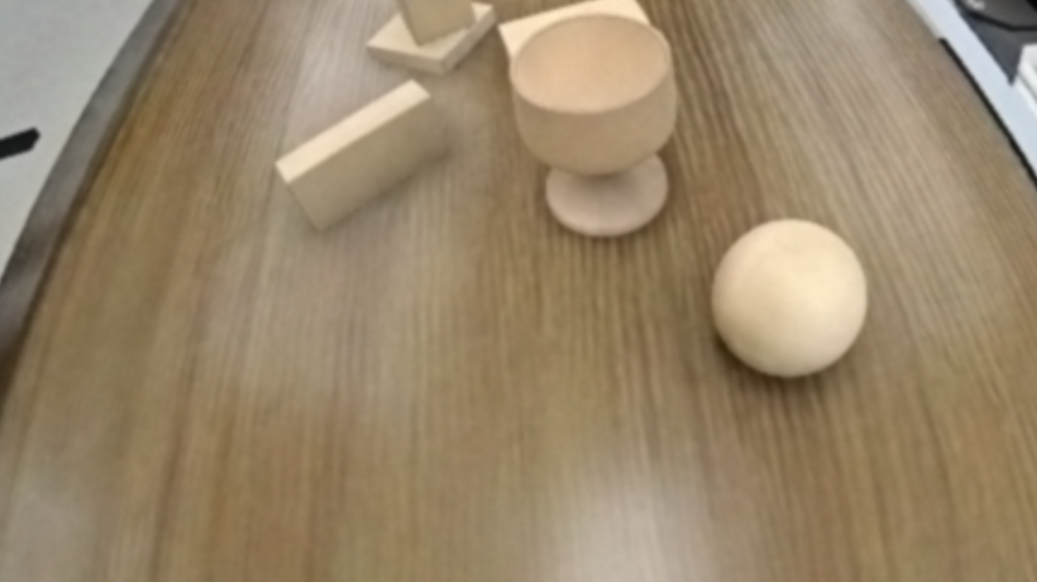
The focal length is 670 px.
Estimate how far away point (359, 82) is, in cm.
29.6
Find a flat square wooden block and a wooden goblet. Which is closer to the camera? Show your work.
Flat square wooden block: at (398, 42), depth ≈ 29.5 cm
Wooden goblet: at (607, 70), depth ≈ 21.2 cm
Compare the depths: 21.2 < 29.5
Answer: wooden goblet
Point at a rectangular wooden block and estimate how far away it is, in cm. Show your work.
Position in the image: (403, 150)
Edges: (294, 199), (435, 110)
Apparent size = √((435 - 294)² + (199 - 110)²) = 167 px
Real size ≈ 6.0 cm
Depth = focal length × real size / apparent size = 670 × 6.0 / 167 = 24.1 cm
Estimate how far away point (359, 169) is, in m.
0.234
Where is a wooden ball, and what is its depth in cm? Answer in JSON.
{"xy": [766, 297], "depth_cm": 15.0}
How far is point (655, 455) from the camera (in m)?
0.167
